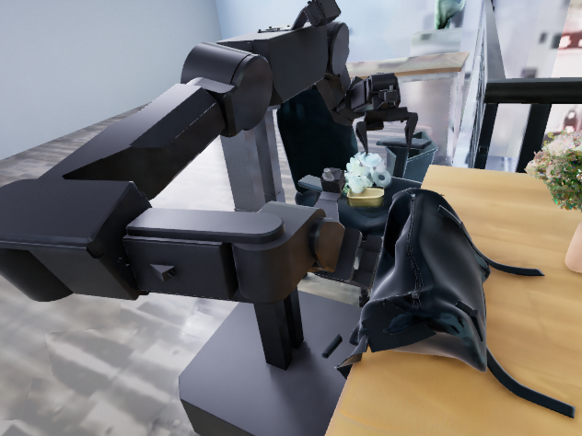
Question: How much more distant from the viewpoint is the black bag seen at (424,230) than the spot at pixel (198,50) (millimeters)?
Answer: 136

Question: How much more distant from the viewpoint is the flowers seen at (370,158) than the spot at pixel (454,268) (millimeters)?
Answer: 1143

Question: How much more distant from the viewpoint is the spot at pixel (408,199) than the spot at pixel (224,103) (millimeters)?
Answer: 300

